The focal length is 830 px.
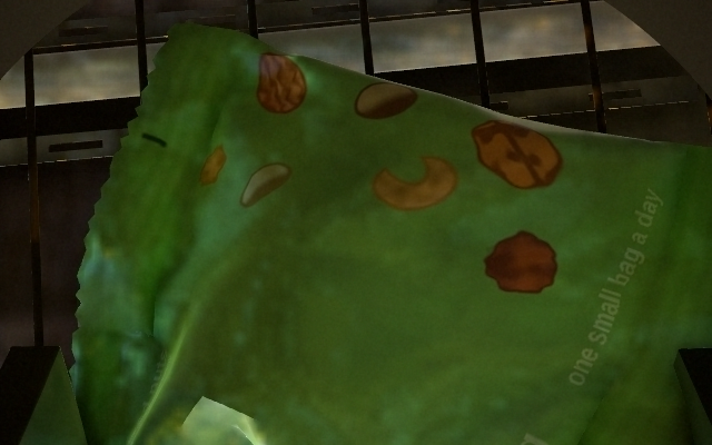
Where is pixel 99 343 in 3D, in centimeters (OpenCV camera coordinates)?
(-4.0, 1.9, 13.0)

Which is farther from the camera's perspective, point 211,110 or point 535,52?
point 535,52

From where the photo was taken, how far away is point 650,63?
19.1cm

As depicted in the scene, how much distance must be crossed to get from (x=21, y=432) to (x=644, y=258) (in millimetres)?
90

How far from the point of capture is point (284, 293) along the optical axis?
0.112m

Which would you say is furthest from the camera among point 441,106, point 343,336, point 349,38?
point 349,38

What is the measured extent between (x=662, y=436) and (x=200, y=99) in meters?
0.088

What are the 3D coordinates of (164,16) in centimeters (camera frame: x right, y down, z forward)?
(-4.3, -4.6, 18.5)

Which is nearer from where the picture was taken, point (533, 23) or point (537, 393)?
point (537, 393)

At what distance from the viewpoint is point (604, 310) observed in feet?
0.401

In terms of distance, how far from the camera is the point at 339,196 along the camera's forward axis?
0.397 feet

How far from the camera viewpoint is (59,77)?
0.547 ft

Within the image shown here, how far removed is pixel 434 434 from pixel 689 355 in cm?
3.7

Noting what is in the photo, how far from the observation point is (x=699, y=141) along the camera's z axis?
0.188m

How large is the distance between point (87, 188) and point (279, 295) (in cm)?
9.0

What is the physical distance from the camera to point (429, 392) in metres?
0.110

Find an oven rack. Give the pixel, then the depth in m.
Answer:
(31, 112), 0.145 m

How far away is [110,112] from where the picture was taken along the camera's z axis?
188 mm
